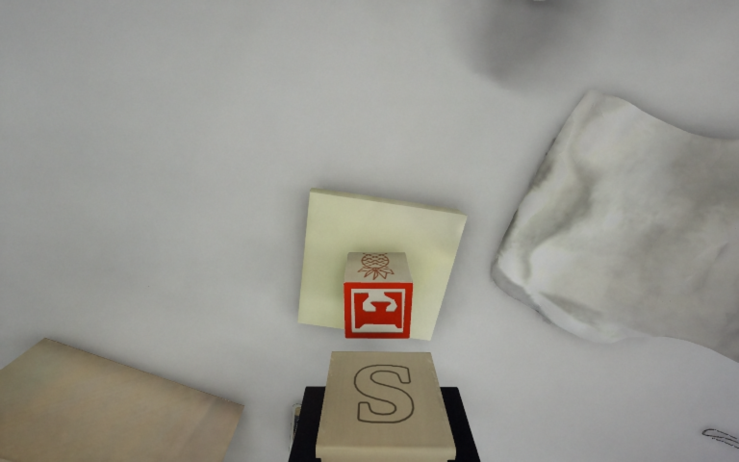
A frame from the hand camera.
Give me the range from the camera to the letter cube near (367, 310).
~13.4 cm.
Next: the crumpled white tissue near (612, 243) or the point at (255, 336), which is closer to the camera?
The crumpled white tissue near (612, 243).
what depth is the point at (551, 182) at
~14.5 cm.
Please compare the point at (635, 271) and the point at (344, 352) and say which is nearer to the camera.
The point at (344, 352).
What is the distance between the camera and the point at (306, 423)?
~7.3 cm.
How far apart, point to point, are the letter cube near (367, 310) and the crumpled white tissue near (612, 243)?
~12.9 cm.
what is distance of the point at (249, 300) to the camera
~18.3 cm.
